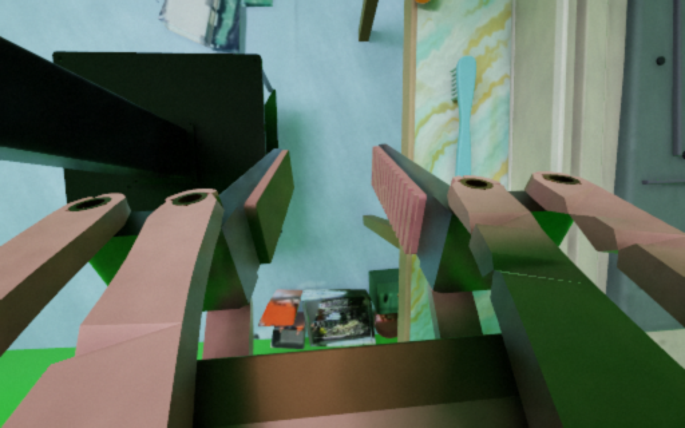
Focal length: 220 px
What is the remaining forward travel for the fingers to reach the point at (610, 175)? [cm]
4.5 cm.

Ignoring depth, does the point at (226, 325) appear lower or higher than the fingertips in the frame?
Lower.

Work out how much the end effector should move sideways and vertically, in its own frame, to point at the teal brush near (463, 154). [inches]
4.7 in right and 0.6 in down.

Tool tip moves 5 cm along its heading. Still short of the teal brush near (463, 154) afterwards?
Yep.

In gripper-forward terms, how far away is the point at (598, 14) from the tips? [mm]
93 mm.

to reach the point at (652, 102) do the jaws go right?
Yep.

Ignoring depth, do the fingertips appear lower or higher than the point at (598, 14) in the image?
Lower.

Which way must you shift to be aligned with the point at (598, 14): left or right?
Right.

